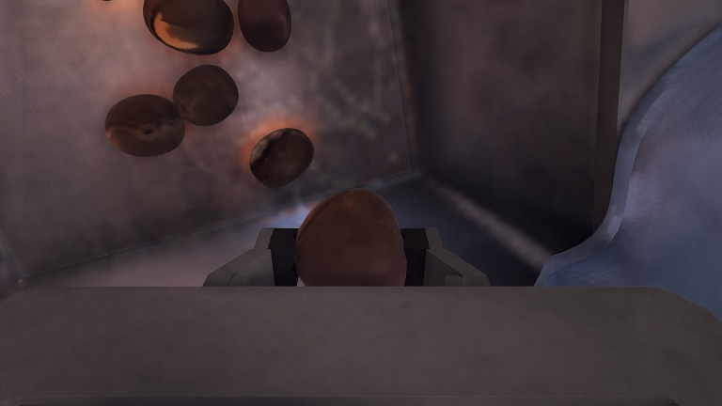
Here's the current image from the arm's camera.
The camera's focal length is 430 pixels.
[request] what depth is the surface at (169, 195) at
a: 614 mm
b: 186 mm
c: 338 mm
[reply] c
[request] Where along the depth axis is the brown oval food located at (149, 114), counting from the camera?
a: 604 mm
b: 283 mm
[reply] b
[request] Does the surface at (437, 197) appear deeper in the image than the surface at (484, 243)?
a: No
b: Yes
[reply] b
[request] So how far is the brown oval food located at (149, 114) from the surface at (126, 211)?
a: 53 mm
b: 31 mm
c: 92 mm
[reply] c
